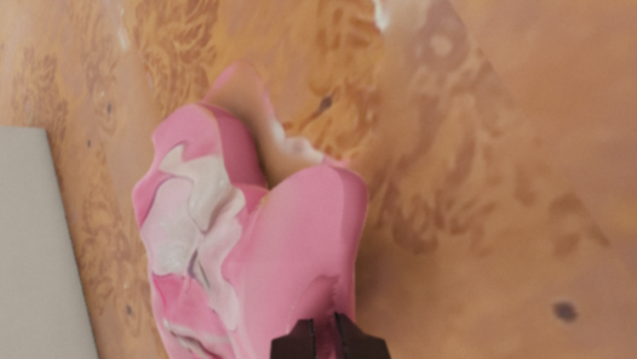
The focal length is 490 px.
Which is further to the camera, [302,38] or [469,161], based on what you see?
[302,38]

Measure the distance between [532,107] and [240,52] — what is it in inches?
7.22

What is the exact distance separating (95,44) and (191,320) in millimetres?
305

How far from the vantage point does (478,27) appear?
202mm

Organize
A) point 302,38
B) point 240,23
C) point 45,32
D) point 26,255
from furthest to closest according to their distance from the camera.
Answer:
point 45,32 → point 26,255 → point 240,23 → point 302,38

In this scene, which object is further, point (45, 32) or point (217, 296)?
point (45, 32)

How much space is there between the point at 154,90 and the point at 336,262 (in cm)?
26.7

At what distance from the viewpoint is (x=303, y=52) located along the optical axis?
0.884 ft

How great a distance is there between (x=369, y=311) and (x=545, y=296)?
82 millimetres

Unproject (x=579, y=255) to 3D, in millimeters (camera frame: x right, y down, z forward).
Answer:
(91, 27, 177)

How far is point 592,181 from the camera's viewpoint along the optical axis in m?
0.174

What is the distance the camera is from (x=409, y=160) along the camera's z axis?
22.4cm

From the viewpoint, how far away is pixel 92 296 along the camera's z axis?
462 millimetres

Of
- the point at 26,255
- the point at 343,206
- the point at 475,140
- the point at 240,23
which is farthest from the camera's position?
the point at 26,255

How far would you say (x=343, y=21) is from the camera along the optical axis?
250 millimetres

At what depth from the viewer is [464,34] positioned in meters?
0.206

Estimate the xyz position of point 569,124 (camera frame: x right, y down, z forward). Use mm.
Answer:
(89, -20, 179)

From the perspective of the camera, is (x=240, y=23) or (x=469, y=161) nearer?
(x=469, y=161)

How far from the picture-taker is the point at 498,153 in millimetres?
196

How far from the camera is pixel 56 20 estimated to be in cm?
53.0

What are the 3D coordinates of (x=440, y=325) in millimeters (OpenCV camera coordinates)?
(52, 62, 213)

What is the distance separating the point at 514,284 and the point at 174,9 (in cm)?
29.8

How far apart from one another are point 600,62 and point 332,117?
121mm
